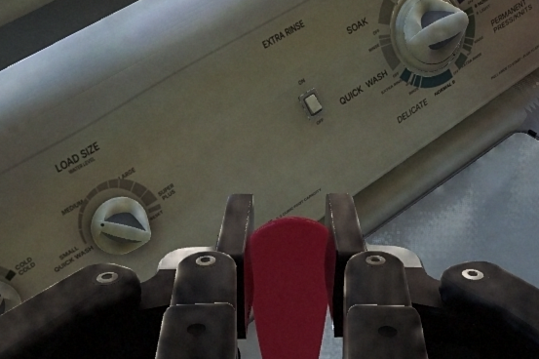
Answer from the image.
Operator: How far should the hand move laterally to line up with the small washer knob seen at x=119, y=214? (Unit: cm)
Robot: 11.4 centimeters left
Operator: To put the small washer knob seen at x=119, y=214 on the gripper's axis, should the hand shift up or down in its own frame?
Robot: down
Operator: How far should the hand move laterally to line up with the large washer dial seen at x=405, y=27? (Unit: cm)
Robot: 9.1 centimeters right
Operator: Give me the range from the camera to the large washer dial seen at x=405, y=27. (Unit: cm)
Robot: 50.8 centimeters
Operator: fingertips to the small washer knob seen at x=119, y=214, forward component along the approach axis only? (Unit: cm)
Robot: 23.3 centimeters
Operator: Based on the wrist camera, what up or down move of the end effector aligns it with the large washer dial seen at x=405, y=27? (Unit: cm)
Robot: 0.5 centimeters up
